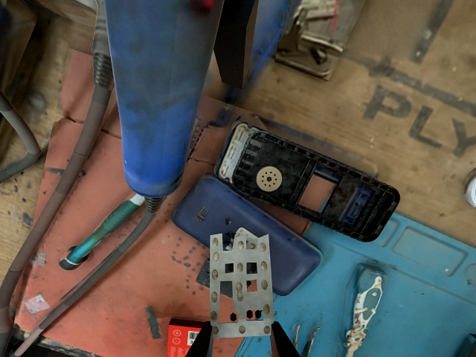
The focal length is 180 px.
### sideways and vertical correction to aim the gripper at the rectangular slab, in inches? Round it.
2 right; 6 up

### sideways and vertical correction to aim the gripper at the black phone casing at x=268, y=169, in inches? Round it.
1 right; 3 up

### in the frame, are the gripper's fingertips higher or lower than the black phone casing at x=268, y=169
lower

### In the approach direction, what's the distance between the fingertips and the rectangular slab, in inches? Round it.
2

